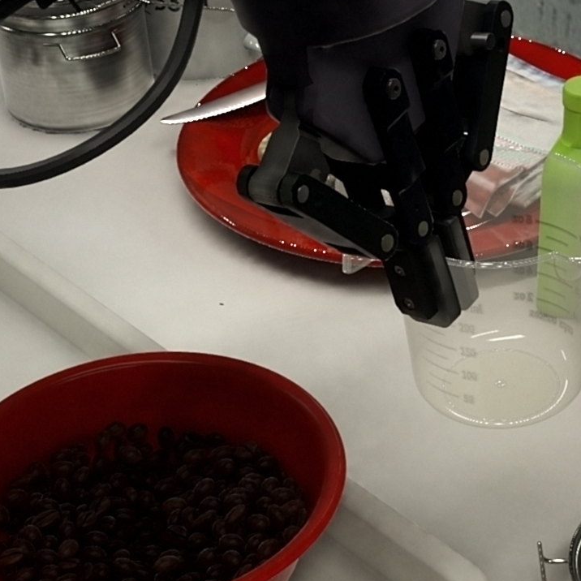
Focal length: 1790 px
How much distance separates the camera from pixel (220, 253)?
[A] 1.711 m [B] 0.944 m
B
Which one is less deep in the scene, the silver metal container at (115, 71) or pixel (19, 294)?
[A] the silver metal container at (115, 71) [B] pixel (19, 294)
B
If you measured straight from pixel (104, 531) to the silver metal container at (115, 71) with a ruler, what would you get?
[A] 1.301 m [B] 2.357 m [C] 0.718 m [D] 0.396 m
D
